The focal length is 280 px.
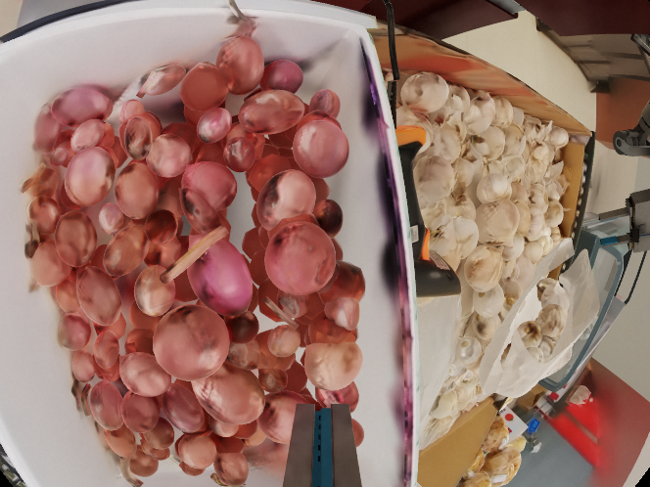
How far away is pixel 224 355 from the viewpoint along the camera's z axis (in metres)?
0.15

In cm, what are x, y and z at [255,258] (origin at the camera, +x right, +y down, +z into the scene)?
(-5.3, 1.2, 20.6)

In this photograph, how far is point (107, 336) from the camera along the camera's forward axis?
0.542 ft

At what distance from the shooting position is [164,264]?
17.7cm

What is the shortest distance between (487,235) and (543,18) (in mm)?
383

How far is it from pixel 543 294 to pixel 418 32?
0.44 m

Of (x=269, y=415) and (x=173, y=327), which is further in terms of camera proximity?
(x=269, y=415)

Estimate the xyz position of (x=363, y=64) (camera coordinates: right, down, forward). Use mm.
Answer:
(25, -117, 152)

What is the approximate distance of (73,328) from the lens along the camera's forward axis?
15.5 centimetres

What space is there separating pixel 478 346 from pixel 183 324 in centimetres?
42.3

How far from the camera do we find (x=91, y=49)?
0.10 metres

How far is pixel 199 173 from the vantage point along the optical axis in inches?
5.96

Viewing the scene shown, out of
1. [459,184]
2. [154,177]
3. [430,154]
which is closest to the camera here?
[154,177]

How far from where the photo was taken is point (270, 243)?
0.14 meters

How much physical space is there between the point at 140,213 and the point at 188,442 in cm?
17.9

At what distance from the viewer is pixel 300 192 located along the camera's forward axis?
153mm

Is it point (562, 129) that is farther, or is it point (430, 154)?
point (562, 129)
